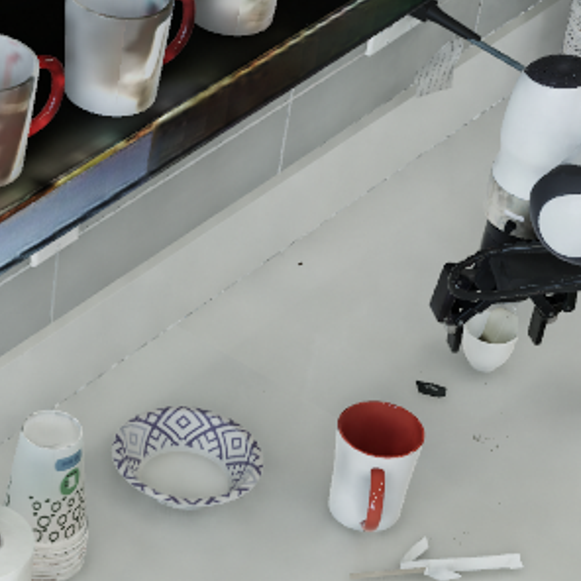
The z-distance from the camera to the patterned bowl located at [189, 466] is 2.78 meters.
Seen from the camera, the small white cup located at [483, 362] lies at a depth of 2.96 meters.
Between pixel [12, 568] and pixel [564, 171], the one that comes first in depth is pixel [12, 568].
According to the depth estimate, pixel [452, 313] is 2.72 meters from the camera.
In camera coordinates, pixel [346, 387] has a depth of 2.93 meters.
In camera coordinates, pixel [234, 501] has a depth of 2.75 meters.
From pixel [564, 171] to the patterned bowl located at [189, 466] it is 0.55 meters.
